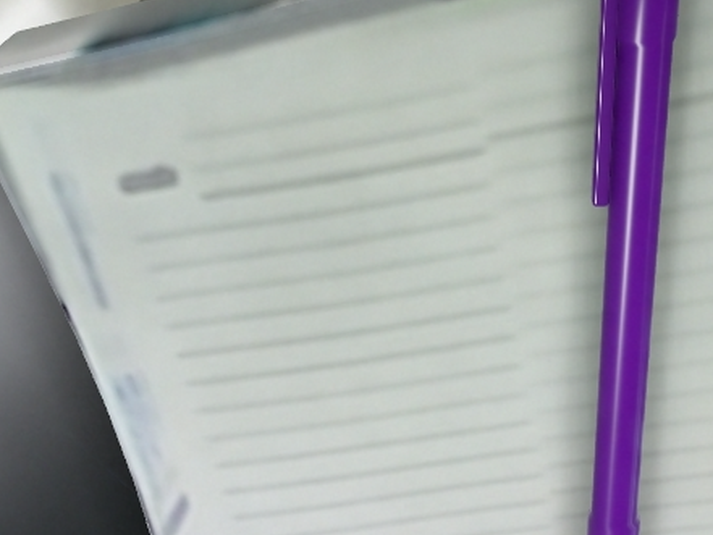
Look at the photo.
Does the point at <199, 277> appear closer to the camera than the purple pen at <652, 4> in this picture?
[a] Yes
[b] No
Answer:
[b]
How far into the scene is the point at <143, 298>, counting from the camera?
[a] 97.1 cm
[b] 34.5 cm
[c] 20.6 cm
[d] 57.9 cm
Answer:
[c]
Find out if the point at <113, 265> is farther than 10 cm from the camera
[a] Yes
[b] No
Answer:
[a]
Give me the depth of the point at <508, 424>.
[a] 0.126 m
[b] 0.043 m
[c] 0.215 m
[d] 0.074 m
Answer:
[c]
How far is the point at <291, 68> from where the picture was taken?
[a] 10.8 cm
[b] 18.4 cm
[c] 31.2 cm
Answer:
[b]
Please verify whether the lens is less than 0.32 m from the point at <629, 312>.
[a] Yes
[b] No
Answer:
[a]
